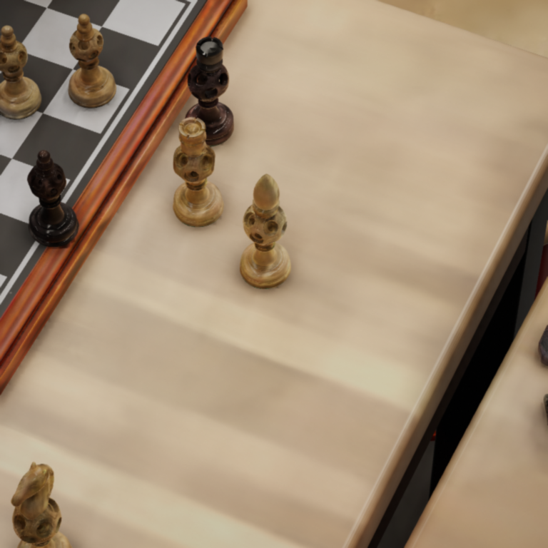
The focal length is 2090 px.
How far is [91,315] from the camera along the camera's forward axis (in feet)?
4.01

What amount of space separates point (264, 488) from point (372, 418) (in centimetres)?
7.6

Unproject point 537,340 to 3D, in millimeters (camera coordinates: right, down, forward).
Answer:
(153, 38, 1210)

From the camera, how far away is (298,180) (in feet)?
4.20

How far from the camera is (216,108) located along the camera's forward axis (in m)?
1.29

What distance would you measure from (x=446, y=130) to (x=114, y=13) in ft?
0.74

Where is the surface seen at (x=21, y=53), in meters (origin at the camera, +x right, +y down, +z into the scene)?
(-0.152, -0.132, 1.254)

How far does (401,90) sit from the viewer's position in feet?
4.34

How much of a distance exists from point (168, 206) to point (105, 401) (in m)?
0.14

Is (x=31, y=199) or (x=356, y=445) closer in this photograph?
(x=356, y=445)

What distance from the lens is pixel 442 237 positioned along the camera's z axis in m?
1.25

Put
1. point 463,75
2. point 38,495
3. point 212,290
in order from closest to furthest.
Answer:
point 38,495 → point 212,290 → point 463,75

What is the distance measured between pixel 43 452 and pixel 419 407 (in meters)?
0.21

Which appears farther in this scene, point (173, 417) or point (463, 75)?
point (463, 75)

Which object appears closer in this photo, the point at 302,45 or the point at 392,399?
the point at 392,399

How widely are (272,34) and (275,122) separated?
7.4 centimetres

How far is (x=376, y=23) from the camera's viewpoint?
53.41 inches

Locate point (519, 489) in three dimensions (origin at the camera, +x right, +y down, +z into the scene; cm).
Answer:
(13.5, 11.8, 115.2)

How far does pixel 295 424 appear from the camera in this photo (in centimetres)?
117.8

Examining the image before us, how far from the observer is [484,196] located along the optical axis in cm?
127.3

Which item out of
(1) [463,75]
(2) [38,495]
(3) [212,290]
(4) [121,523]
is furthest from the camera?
(1) [463,75]

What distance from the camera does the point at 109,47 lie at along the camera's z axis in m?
1.32

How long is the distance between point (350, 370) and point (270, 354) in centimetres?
4.8
